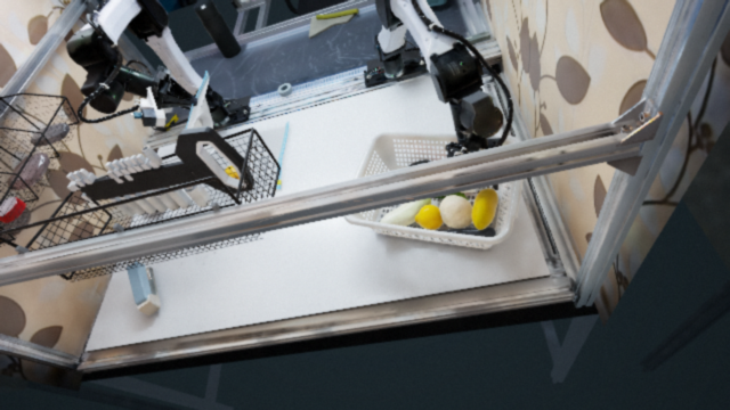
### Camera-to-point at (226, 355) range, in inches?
36.9 inches.

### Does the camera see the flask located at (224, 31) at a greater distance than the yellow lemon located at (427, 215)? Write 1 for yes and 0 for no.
1

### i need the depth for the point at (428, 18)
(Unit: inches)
28.9 inches.

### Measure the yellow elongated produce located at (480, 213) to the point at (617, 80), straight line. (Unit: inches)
13.6 inches.

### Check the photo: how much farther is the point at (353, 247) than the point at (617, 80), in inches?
16.4 inches.

